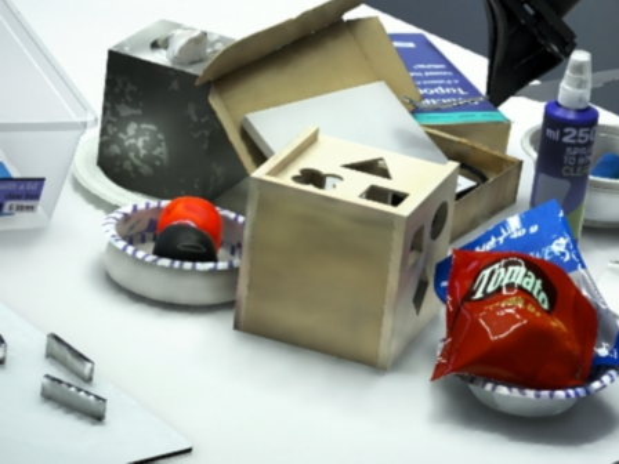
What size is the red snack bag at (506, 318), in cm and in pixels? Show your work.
Physical span ≈ 12.5 cm
Opposite edges: (446, 313), (596, 327)
Span in the image = √((596 − 446)² + (327 − 313)²) = 151 px
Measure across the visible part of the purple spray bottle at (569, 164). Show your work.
Physical span ≈ 5.1 cm
Opposite edges: (536, 159), (591, 168)
Span in the image = √((591 − 536)² + (168 − 159)²) = 56 px
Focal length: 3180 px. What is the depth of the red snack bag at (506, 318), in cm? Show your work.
Depth = focal length × physical span / span in the image = 3180 × 12.5 / 151 = 263.2 cm
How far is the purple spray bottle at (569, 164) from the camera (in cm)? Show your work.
Depth = focal length × physical span / span in the image = 3180 × 5.1 / 56 = 289.6 cm
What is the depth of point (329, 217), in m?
2.635
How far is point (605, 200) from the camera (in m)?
2.983
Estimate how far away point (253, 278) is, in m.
2.676
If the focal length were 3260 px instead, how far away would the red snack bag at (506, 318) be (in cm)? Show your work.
Depth = focal length × physical span / span in the image = 3260 × 12.5 / 151 = 269.9 cm
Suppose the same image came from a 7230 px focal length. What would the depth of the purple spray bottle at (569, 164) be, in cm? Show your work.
Depth = focal length × physical span / span in the image = 7230 × 5.1 / 56 = 658.4 cm
